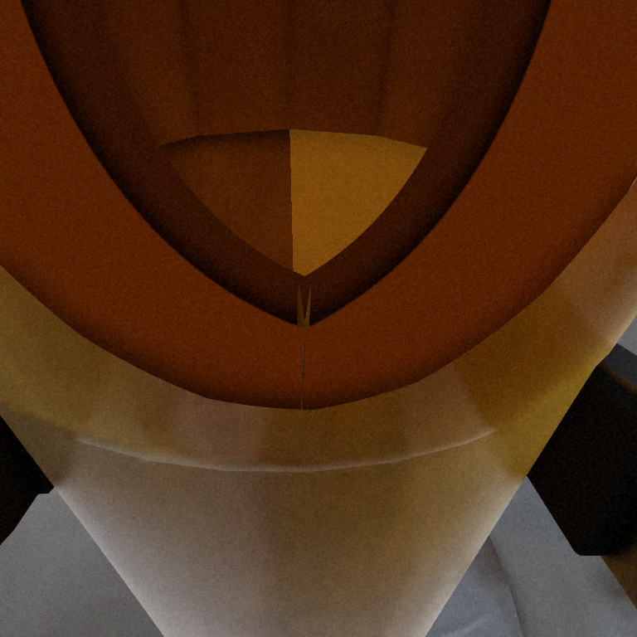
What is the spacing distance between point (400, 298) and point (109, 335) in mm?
16

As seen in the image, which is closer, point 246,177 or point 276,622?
point 276,622

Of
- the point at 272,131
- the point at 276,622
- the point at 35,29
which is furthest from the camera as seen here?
the point at 272,131

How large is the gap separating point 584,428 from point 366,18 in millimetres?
65

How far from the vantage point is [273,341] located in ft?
0.062

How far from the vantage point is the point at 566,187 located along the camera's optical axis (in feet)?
0.059

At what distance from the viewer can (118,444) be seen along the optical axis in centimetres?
2.1

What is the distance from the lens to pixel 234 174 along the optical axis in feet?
0.259

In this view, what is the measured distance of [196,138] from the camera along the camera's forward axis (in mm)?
72

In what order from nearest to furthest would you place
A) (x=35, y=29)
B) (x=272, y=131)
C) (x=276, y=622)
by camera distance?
(x=35, y=29) < (x=276, y=622) < (x=272, y=131)

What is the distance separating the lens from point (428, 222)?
18 millimetres

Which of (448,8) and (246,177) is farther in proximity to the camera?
(246,177)

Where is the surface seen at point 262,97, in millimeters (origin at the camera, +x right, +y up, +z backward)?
(-10, 38, -67)

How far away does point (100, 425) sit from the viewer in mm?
20

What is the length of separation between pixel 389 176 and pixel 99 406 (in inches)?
2.83

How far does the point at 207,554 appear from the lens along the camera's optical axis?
30mm

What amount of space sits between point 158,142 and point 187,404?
0.059m

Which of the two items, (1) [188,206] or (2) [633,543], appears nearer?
(1) [188,206]

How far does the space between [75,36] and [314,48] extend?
0.061 metres

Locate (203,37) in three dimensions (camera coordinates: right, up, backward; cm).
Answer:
(-1.8, 4.3, -5.9)

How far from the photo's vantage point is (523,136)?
0.051ft

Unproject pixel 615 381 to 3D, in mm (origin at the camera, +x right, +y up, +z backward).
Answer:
(32, -7, -42)
